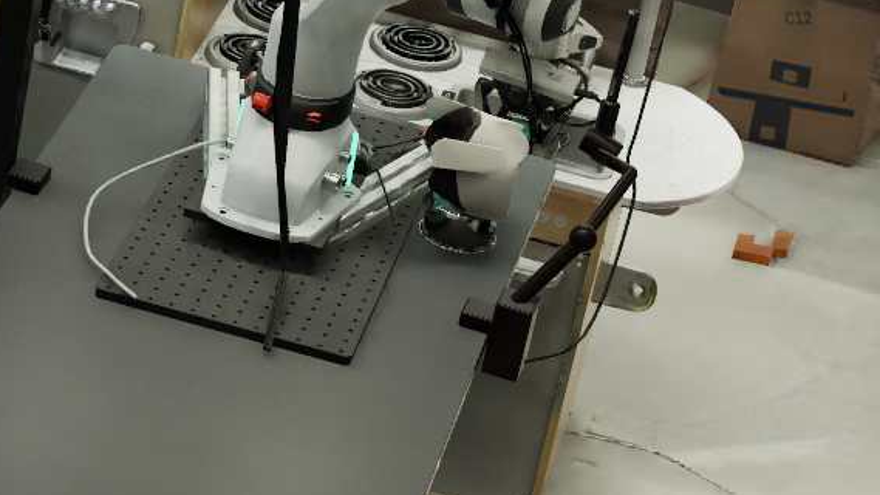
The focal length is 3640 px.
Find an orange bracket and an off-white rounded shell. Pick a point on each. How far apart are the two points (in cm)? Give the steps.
Orange bracket: at (764, 254), depth ≈ 604.8 cm
Off-white rounded shell: at (481, 192), depth ≈ 432.9 cm
Offset across the image ≈ 54.9 cm
Depth offset = 604.8 - 432.9 = 171.9 cm
Total distance = sqrt(offset across the image^2 + depth offset^2) = sqrt(54.9^2 + 171.9^2) = 180.5 cm
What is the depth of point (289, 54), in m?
4.185
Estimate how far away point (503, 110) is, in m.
5.000
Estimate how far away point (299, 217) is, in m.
4.260
